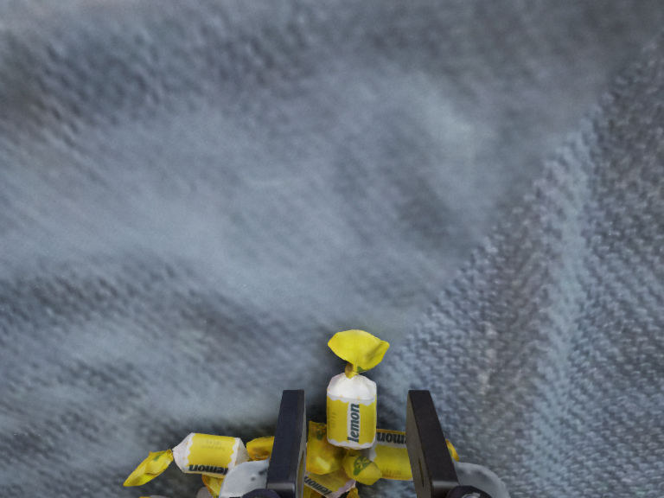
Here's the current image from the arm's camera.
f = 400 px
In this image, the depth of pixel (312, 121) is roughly 11 centimeters.
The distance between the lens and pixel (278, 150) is 12 centimeters.
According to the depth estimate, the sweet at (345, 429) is 13 centimeters from the camera.
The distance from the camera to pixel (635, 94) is 11 centimeters.
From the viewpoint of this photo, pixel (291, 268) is 13 centimeters away.
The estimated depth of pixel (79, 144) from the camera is 11 centimeters.
